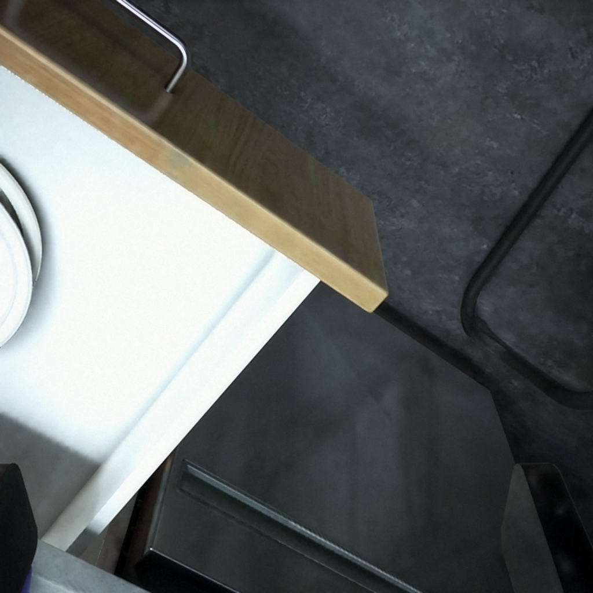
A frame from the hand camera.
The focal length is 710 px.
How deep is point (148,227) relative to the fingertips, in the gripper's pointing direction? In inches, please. About 15.7 in.
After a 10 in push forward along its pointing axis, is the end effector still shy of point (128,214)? yes
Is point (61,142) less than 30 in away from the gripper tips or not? yes
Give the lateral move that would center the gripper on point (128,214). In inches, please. Roughly 4.9 in to the left for point (128,214).
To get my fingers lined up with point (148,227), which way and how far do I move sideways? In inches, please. Approximately 4.3 in to the left.
